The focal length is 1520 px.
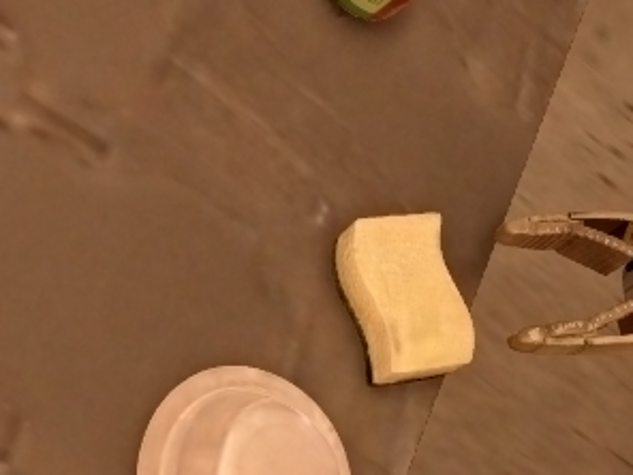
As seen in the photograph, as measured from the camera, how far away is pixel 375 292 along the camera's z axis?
99.1 centimetres

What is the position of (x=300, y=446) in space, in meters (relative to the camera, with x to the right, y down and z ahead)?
(-0.010, 0.125, 0.907)

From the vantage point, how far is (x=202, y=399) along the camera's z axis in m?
0.926

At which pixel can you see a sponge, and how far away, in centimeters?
(396, 311), 99.6 centimeters

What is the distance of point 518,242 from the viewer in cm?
104.4

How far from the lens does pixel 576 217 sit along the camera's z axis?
103.5 centimetres

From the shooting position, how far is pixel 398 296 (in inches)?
39.41

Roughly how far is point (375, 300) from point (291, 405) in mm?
89

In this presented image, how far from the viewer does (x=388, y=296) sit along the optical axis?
3.268 feet

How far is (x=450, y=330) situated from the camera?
39.96 inches

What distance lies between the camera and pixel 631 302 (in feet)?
3.345

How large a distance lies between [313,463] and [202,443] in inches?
2.73

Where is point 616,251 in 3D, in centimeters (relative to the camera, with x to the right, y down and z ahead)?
(19.8, 1.0, 103.2)
